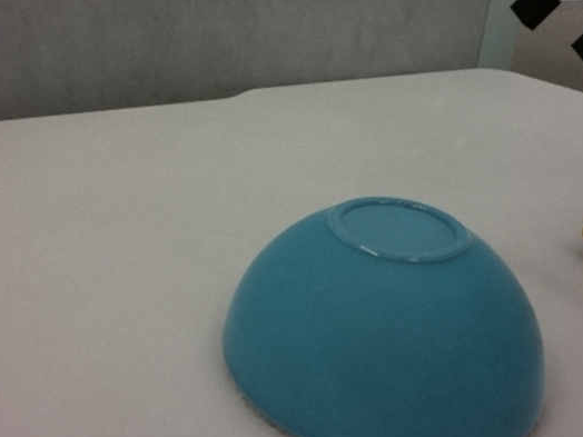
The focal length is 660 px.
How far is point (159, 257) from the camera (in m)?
0.39
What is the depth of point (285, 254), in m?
0.29
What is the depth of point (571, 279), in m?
0.39
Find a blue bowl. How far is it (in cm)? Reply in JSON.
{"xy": [313, 317], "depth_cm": 25.8}
